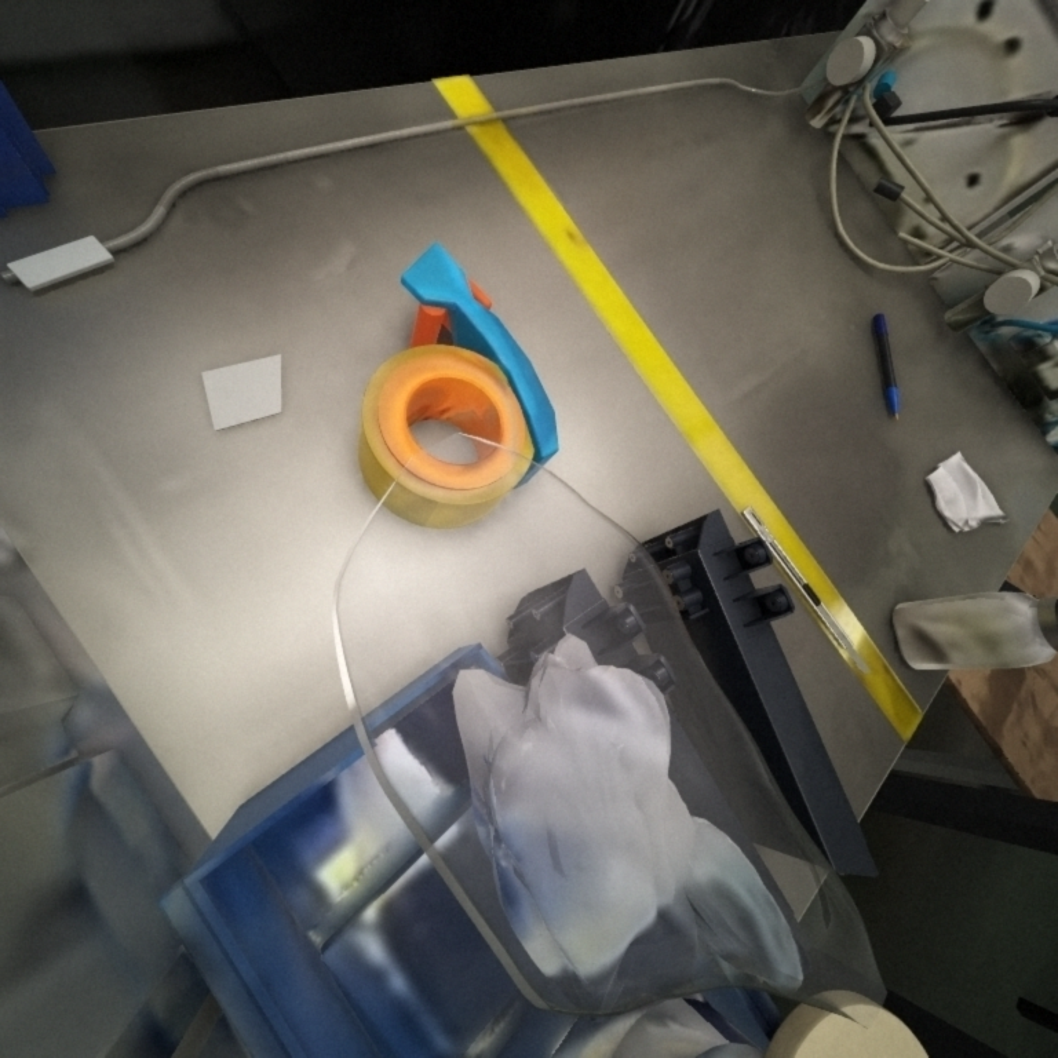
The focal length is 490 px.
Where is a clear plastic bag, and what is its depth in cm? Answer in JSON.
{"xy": [531, 791], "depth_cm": 13.0}
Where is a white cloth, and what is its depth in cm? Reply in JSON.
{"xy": [958, 502], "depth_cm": 51.2}
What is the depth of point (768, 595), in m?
0.276
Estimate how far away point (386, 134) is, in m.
0.383
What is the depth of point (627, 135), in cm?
50.0
